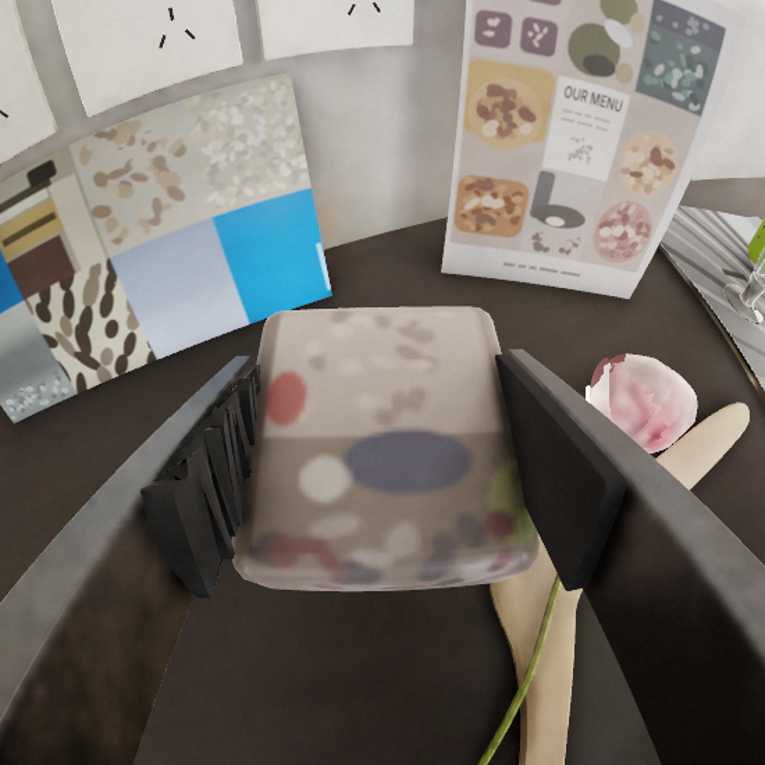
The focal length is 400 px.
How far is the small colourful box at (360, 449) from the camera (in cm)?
7.3
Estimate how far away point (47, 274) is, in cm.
16.9
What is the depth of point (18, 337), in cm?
17.5
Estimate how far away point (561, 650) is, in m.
0.125
